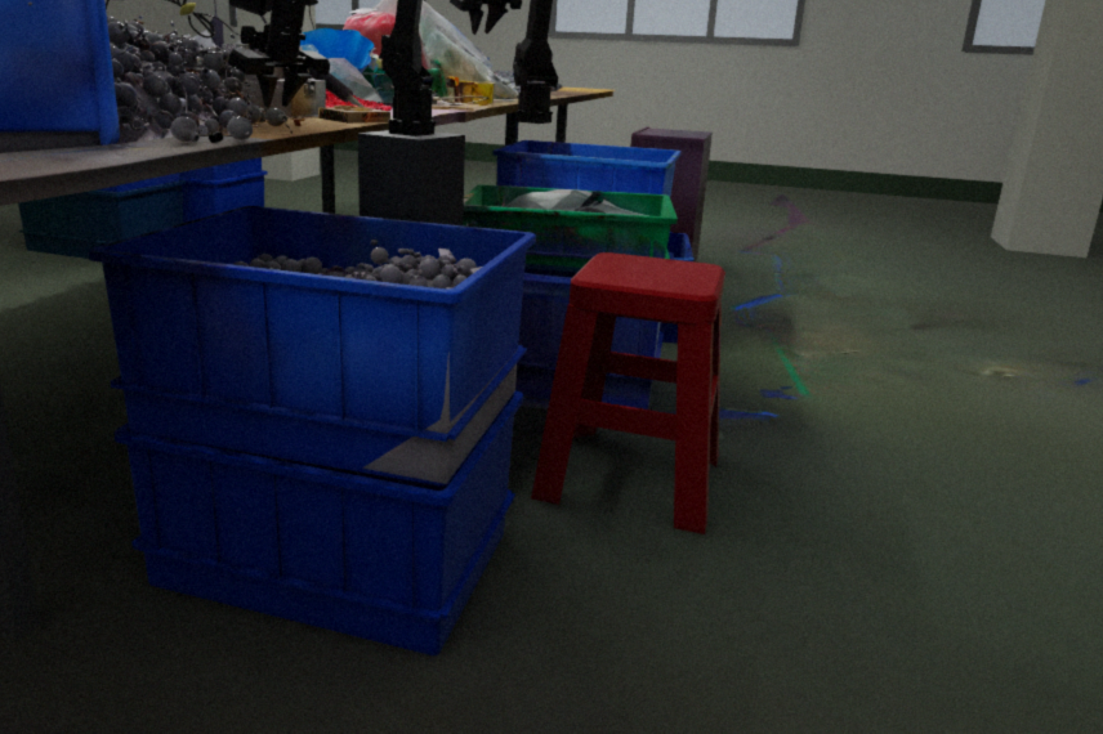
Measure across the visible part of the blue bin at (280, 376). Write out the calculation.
True size ~ 62.8 cm
Opposite edges: (112, 323), (517, 361)
Size in the image = sqrt((517 - 112)**2 + (361 - 323)**2) = 407 px
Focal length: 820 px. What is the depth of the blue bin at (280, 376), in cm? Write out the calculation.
Depth = focal length * true size / size in the image = 820 * 62.8 / 407 = 126.5 cm
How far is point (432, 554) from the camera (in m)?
1.17
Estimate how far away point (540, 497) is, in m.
1.67
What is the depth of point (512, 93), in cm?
272.5
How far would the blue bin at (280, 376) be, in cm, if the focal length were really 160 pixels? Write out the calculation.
Depth = focal length * true size / size in the image = 160 * 62.8 / 407 = 24.7 cm
